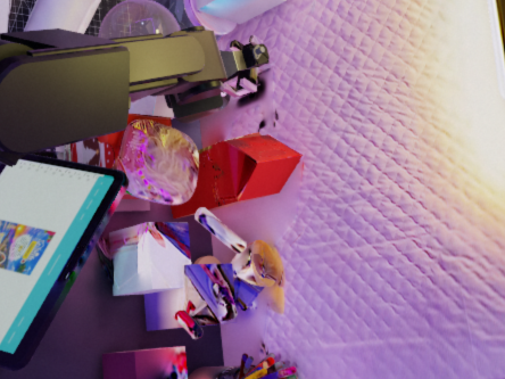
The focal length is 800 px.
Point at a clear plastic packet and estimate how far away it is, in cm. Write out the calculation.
Position in the image: (172, 156)
Opposite edges: (149, 201), (167, 126)
Size in the image = √((167 − 149)² + (201 − 126)²) = 77 px
Real size ≈ 10.6 cm
Distance from the camera = focal length × real size ÷ size in the image = 800 × 10.6 ÷ 77 = 110.1 cm
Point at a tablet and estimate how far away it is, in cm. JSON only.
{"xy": [19, 294], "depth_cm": 89.0}
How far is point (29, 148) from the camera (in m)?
0.669
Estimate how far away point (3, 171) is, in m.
1.010
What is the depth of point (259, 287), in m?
1.147
